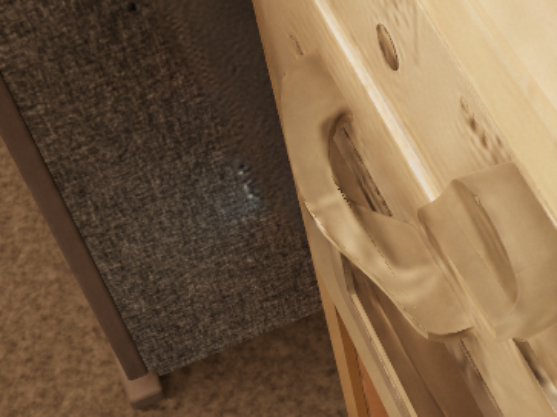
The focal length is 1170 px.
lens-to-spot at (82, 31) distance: 689 millimetres.
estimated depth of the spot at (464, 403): 416 millimetres.
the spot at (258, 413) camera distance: 929 millimetres.
